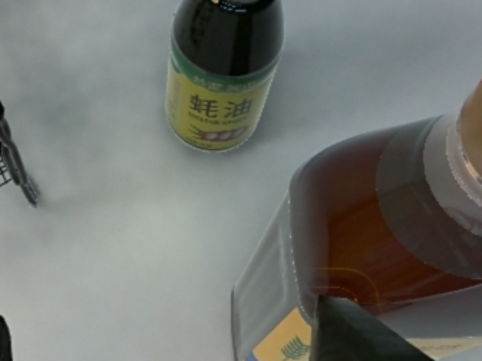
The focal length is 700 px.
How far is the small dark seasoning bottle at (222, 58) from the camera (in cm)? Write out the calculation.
Real span ≈ 5.2 cm
Endpoints: (169, 48), (275, 69)
Span in the image = √((275 − 169)² + (69 − 48)²) = 108 px
Depth = focal length × real span ÷ span in the image = 700 × 5.2 ÷ 108 = 33.7 cm
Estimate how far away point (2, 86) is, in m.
0.420
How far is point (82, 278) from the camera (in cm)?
38.0
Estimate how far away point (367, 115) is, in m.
0.419
